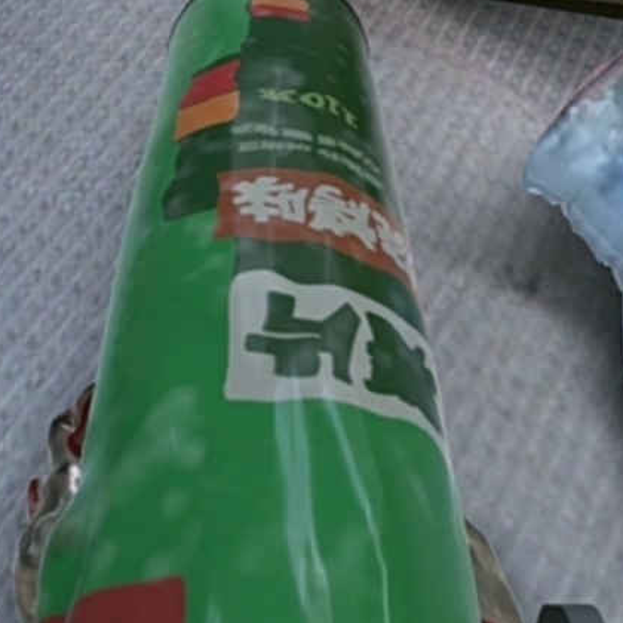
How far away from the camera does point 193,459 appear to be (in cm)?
10.1

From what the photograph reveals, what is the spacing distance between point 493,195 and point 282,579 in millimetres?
206

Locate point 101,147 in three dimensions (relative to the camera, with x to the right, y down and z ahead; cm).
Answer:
(-7.9, -6.2, 26.6)

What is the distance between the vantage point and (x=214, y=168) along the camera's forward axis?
0.484 feet

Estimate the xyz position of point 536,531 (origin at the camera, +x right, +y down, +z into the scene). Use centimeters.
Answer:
(6.6, 6.5, 22.1)

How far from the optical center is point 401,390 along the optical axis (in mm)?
119

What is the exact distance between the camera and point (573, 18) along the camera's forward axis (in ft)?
0.989

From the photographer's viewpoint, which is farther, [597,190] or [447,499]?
[597,190]

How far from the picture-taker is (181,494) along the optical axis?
9.7cm

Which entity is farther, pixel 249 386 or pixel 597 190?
pixel 597 190

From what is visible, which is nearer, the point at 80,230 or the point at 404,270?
the point at 404,270

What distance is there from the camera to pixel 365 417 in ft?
0.357

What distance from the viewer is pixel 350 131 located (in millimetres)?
167

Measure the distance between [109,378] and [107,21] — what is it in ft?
0.714

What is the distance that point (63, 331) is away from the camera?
0.237 m

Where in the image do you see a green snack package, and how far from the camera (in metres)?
[315,508], 0.096 metres

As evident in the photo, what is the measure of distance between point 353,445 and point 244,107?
0.294 feet

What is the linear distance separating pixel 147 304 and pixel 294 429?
40mm
